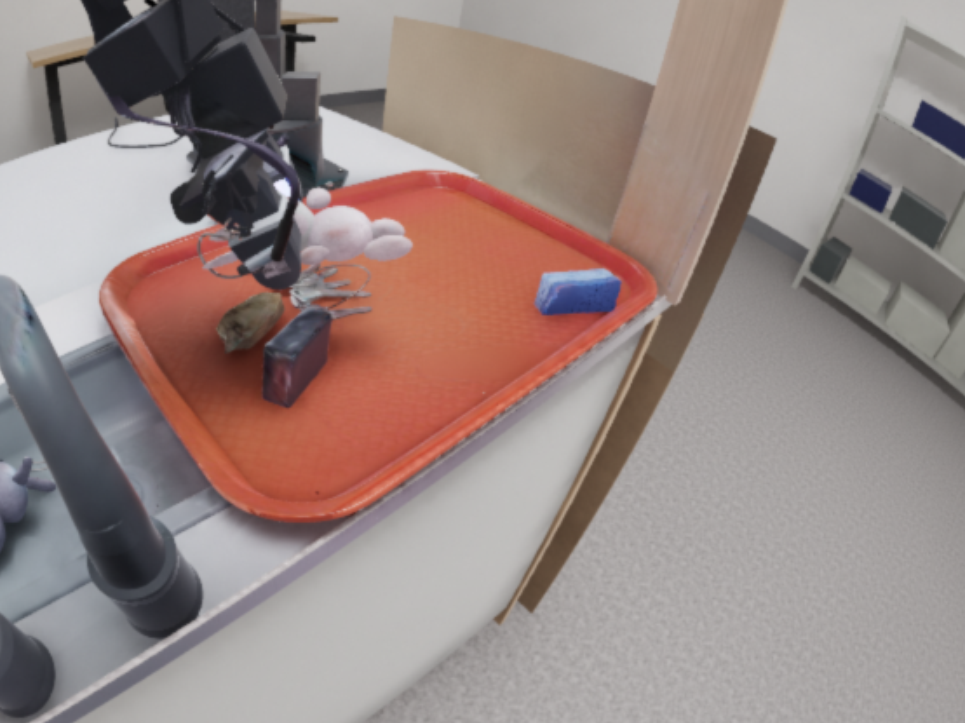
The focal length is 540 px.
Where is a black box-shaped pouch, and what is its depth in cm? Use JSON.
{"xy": [290, 370], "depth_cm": 28.5}
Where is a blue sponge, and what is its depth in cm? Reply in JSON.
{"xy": [553, 297], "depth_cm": 39.6}
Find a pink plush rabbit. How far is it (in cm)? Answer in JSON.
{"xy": [342, 239], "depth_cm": 27.4}
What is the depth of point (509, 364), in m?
0.359
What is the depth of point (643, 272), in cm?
46.0
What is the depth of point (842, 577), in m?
1.104
